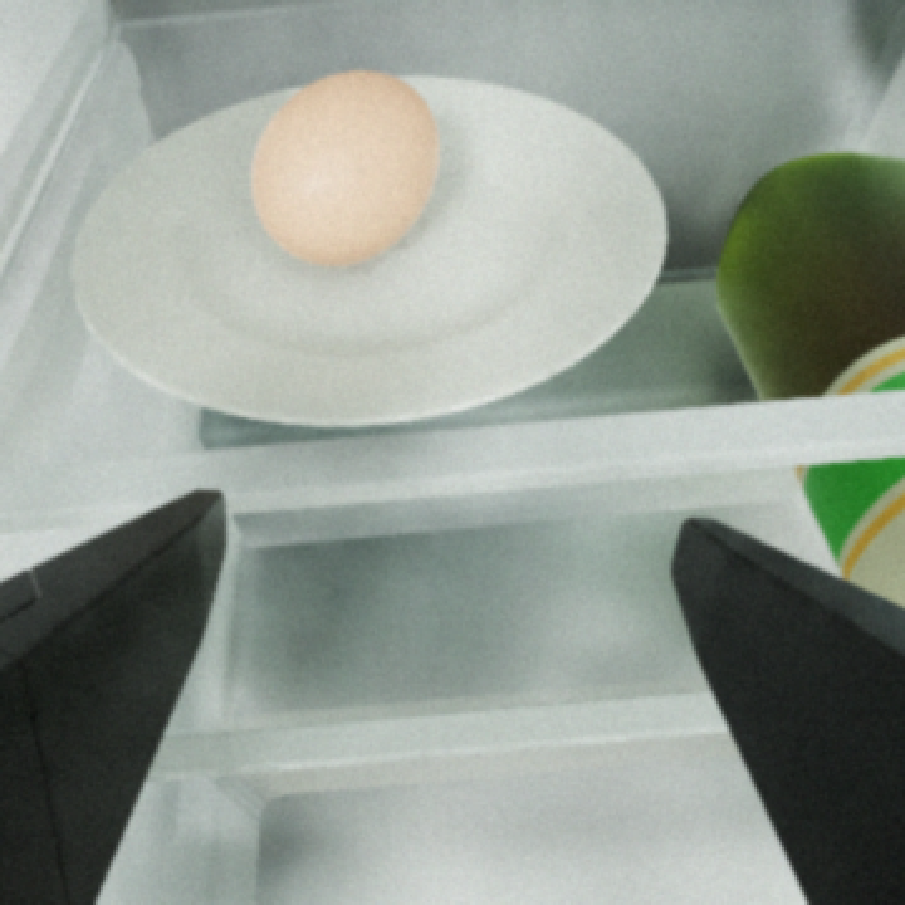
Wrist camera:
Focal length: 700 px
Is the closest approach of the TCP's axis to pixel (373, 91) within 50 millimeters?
No
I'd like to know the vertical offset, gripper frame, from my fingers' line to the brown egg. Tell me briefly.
Should be 52 millimeters up.
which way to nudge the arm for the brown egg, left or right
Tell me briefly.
Left, no doubt.
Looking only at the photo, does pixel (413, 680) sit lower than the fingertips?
Yes.
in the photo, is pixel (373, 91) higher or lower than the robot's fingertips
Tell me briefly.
In the photo, pixel (373, 91) appears higher than the robot's fingertips.
